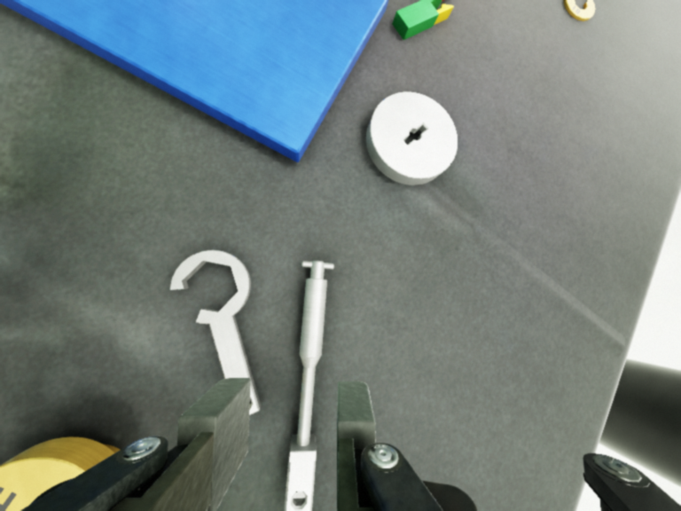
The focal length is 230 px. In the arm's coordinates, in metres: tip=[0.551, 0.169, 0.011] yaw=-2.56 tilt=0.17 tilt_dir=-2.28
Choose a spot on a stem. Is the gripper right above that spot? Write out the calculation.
Stem: at (294, 480)
Spot straight below the gripper: (297, 352)
Gap right in the picture ≈ 0.001 m
Gap up in the picture ≈ -0.050 m
Picture right, in the arm's axes = (cos(yaw), sin(yaw)) = (cos(-2.56), sin(-2.56)) = (-0.836, -0.549)
Picture up, in the arm's axes = (-sin(yaw), cos(yaw)) = (0.549, -0.836)
Move = gap right × picture right + gap up × picture up = 0.001 × (-0.836, -0.549) + (-0.050) × (0.549, -0.836) = (-0.028, 0.041) m
New position = tip + move = (0.551, 0.169) + (-0.028, 0.041) = (0.523, 0.210) m
Length of the move = √((-0.028)² + 0.041²) = 0.050 m
Lined up (within 0.02 m)? 0.050 ≥ 0.02, so no
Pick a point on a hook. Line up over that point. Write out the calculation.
Hook: at (224, 347)
Spot straight below the gripper: (297, 352)
Gap right in the picture ≈ -0.034 m
Gap up in the picture ≈ 0.005 m
Picture right, in the arm's axes = (cos(yaw), sin(yaw)) = (cos(-2.56), sin(-2.56)) = (-0.836, -0.549)
Picture up, in the arm's axes = (-sin(yaw), cos(yaw)) = (0.549, -0.836)
Move = gap right × picture right + gap up × picture up = -0.034 × (-0.836, -0.549) + 0.005 × (0.549, -0.836) = (0.031, 0.014) m
New position = tip + move = (0.551, 0.169) + (0.031, 0.014) = (0.582, 0.183) m
Length of the move = √(0.031² + 0.014²) = 0.034 m
Lined up already (within 0.02 m)? 0.034 ≥ 0.02, so no
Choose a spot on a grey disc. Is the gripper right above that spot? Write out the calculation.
Grey disc: at (426, 153)
Spot straight below the gripper: (297, 352)
Gap right in the picture ≈ 0.073 m
Gap up in the picture ≈ 0.113 m
Picture right, in the arm's axes = (cos(yaw), sin(yaw)) = (cos(-2.56), sin(-2.56)) = (-0.836, -0.549)
Picture up, in the arm's axes = (-sin(yaw), cos(yaw)) = (0.549, -0.836)
Move = gap right × picture right + gap up × picture up = 0.073 × (-0.836, -0.549) + 0.113 × (0.549, -0.836) = (0.001, -0.135) m
New position = tip + move = (0.551, 0.169) + (0.001, -0.135) = (0.552, 0.034) m
Length of the move = √(0.001² + (-0.135)²) = 0.135 m
Lined up (within 0.02 m)? 0.135 ≥ 0.02, so no
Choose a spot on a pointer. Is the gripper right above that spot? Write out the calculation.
Pointer: at (408, 22)
Spot straight below the gripper: (297, 352)
Gap right in the picture ≈ 0.066 m
Gap up in the picture ≈ 0.206 m
Picture right, in the arm's axes = (cos(yaw), sin(yaw)) = (cos(-2.56), sin(-2.56)) = (-0.836, -0.549)
Picture up, in the arm's axes = (-sin(yaw), cos(yaw)) = (0.549, -0.836)
Move = gap right × picture right + gap up × picture up = 0.066 × (-0.836, -0.549) + 0.206 × (0.549, -0.836) = (0.058, -0.208) m
New position = tip + move = (0.551, 0.169) + (0.058, -0.208) = (0.609, -0.039) m
Length of the move = √(0.058² + (-0.208)²) = 0.216 m
Lined up (within 0.02 m)? 0.216 ≥ 0.02, so no
